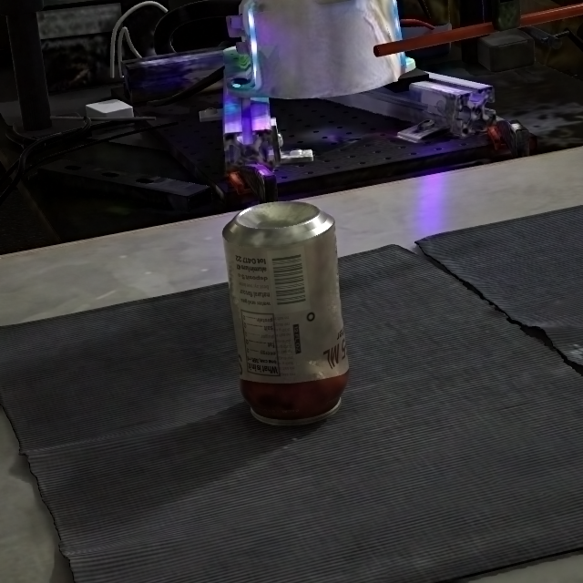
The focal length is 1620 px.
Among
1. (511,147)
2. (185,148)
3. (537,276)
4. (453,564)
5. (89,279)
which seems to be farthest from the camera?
(185,148)

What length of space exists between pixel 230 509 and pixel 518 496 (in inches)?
5.99

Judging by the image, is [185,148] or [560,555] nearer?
[560,555]

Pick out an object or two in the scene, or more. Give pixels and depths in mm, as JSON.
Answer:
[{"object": "red straw", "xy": [427, 40], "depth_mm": 1157}]

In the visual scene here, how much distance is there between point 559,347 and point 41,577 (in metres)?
0.371

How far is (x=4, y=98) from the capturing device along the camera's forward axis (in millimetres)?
1864

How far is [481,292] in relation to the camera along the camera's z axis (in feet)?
3.646

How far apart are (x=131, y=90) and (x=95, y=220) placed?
0.341 meters

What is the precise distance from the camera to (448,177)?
1.378 m

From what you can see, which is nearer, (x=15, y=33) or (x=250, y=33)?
(x=250, y=33)

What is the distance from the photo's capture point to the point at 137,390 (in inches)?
39.96

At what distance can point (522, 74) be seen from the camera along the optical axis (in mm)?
1769

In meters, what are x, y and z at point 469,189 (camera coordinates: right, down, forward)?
(0.148, -0.085, 1.343)

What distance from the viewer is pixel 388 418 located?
37.24 inches

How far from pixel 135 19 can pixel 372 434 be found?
1.040 meters

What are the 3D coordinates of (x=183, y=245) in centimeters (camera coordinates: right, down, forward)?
(-8.5, -3.6, 127.3)

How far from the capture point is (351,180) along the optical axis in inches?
57.21

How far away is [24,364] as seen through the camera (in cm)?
106.9
